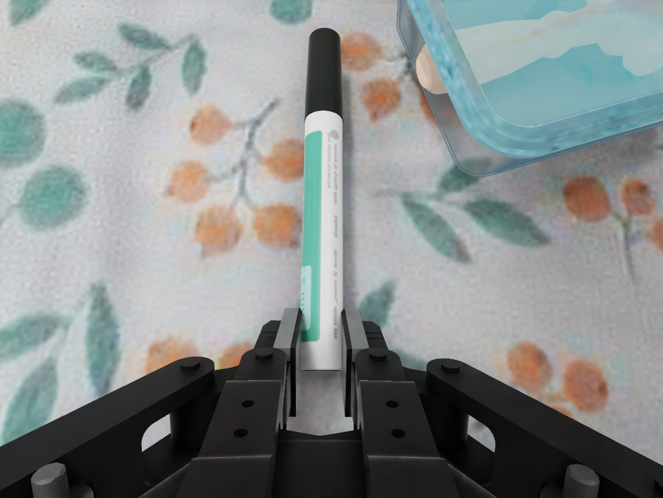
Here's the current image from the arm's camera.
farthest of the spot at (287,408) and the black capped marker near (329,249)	The black capped marker near (329,249).
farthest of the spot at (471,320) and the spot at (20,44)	The spot at (20,44).
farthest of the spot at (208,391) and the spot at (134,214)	The spot at (134,214).
